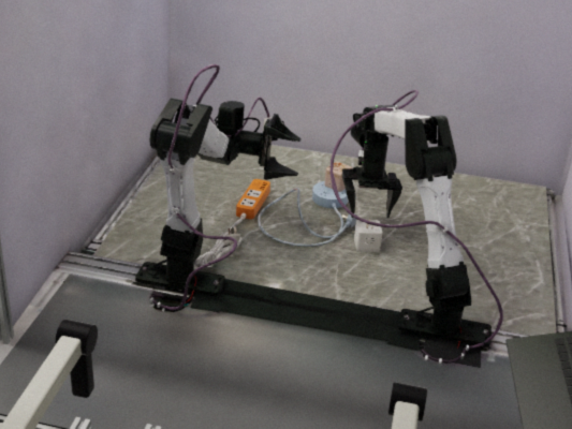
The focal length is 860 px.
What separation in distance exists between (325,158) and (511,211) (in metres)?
0.563

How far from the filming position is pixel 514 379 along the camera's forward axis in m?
1.366

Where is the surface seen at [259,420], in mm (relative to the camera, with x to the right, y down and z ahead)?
(-52, 397, 1650)

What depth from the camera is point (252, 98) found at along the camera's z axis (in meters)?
2.572

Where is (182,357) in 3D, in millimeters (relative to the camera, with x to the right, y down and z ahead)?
(-214, 298, 1787)

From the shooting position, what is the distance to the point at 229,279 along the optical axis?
2025mm

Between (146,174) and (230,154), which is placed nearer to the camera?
(230,154)

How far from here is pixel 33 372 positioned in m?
1.724

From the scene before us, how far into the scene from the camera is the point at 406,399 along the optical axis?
1.223m

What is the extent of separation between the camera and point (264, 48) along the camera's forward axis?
8.147 feet

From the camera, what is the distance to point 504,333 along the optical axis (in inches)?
75.59

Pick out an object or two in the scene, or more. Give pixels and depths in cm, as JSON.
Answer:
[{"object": "orange power strip", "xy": [249, 206], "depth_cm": 225.4}]

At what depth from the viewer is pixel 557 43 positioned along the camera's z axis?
2.291 metres

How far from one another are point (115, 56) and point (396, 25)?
77.4 centimetres

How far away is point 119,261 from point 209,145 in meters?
0.381

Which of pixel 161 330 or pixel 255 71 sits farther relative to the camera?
pixel 255 71

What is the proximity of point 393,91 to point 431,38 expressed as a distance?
19.2cm
